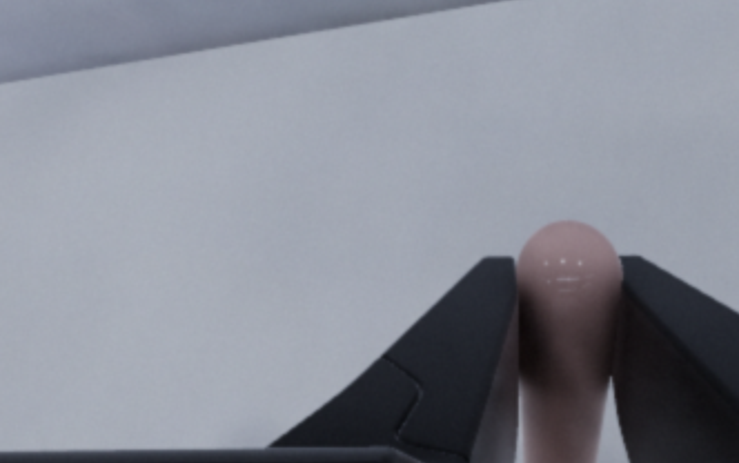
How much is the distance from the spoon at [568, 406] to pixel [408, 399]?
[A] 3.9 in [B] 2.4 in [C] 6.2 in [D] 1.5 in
D
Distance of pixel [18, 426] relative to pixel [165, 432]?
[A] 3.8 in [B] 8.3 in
A
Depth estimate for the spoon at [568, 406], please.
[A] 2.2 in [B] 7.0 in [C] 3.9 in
C
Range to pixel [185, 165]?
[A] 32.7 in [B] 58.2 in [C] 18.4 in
C
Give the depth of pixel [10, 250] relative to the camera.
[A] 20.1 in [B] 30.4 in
A
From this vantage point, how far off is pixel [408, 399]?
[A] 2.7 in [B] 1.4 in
A
